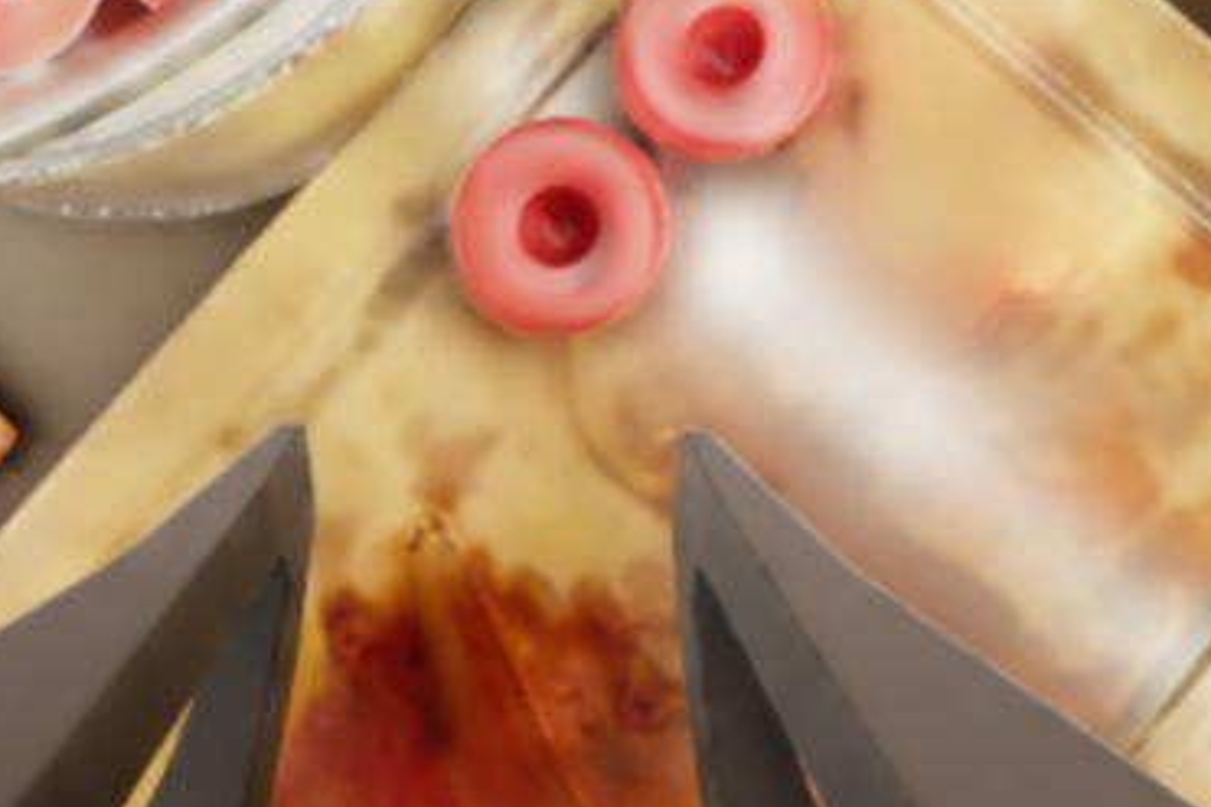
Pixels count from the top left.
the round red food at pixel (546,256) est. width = 3.5 cm.
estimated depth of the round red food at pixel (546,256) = 16.8 cm.
